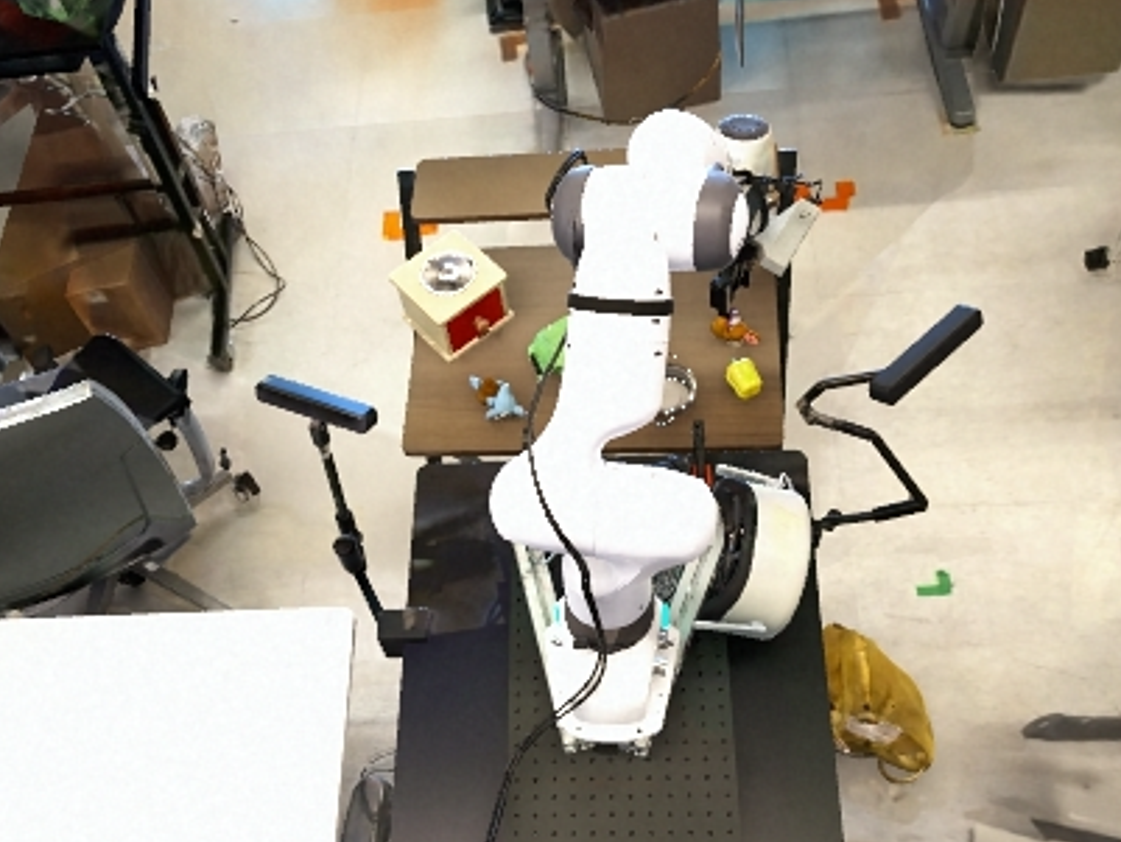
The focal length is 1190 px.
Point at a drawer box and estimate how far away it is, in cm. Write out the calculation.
Location: (487, 314)
Edges: (422, 250), (484, 337)
Size in the image = √((484 - 422)² + (337 - 250)²) = 107 px
True size ≈ 18.1 cm
Depth = focal length · true size / size in the image = 1190 · 18.1 / 107 = 201.3 cm
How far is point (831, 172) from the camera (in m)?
3.100
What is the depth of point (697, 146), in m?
1.324
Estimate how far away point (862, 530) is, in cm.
260.2
